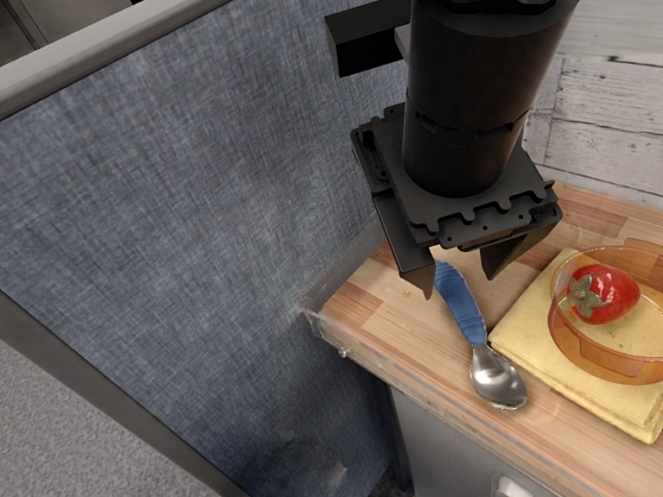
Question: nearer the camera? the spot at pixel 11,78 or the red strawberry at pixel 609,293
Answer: The spot at pixel 11,78

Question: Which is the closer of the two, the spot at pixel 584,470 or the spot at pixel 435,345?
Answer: The spot at pixel 584,470

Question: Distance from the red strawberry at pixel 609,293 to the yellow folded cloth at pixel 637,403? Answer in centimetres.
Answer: Around 6 cm

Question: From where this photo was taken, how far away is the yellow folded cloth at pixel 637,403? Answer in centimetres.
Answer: Around 25 cm

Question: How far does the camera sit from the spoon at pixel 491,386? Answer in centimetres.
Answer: Around 29 cm

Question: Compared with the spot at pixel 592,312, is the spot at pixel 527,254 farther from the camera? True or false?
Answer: True

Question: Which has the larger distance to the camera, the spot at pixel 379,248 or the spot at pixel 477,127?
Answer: The spot at pixel 379,248

